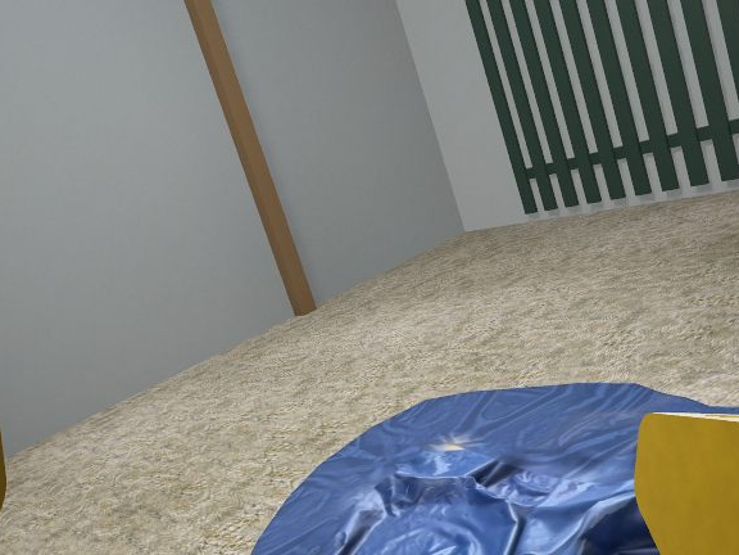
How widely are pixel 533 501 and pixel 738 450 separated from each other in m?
1.16

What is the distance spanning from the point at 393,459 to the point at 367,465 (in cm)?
6.0

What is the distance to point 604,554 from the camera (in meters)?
0.72

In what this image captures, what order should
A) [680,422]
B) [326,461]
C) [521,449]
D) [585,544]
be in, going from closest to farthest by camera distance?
[680,422], [585,544], [521,449], [326,461]

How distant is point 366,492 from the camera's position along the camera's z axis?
4.332 ft

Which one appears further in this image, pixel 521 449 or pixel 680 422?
pixel 521 449

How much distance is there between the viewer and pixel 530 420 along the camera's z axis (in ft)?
4.66

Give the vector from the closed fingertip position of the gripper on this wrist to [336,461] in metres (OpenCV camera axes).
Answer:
(-0.072, 0.417, 1.427)

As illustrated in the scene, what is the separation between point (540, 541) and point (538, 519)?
5.8cm

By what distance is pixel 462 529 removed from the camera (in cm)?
113.3

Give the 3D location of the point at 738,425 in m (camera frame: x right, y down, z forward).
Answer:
(0.042, 0.017, 0.076)

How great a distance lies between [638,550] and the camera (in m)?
0.72

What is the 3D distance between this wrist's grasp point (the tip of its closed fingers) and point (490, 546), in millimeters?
1055

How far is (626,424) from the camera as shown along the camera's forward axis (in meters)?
1.14

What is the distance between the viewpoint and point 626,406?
1.36m

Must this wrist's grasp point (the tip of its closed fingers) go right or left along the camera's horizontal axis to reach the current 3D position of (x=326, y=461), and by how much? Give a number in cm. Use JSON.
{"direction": "left", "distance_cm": 9.8}

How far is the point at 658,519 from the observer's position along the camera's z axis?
0.310 ft

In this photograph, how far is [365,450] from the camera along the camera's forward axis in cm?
153.3

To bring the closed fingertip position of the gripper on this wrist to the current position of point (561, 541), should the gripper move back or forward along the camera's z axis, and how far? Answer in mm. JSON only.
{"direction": "forward", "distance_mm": 778}

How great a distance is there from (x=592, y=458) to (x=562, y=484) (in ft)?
0.25

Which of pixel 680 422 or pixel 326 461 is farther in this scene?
pixel 326 461

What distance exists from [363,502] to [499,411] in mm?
412

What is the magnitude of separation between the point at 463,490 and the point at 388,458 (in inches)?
10.30

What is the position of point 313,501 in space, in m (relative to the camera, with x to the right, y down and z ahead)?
(-0.121, 0.482, 1.361)

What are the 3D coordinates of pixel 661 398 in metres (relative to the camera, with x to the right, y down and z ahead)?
(0.586, 0.245, 1.332)

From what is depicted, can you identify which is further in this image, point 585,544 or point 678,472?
point 585,544

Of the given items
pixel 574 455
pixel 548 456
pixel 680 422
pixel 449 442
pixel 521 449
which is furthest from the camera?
pixel 449 442
